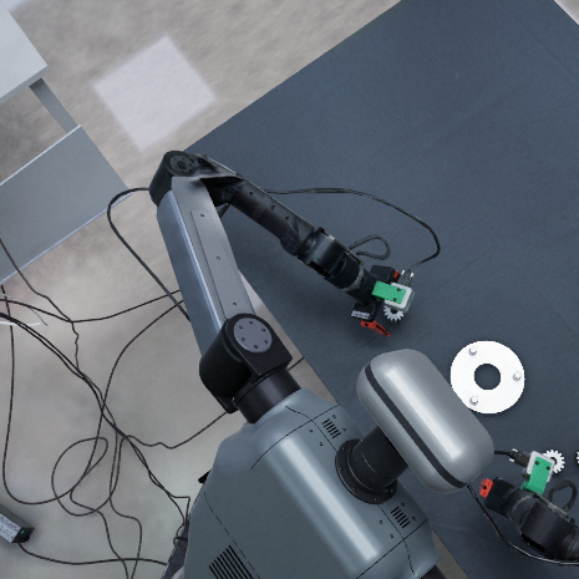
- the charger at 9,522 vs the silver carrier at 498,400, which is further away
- the charger
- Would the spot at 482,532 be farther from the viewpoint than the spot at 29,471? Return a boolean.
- false
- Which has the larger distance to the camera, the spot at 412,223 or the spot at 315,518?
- the spot at 412,223
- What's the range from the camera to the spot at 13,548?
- 8.5 feet
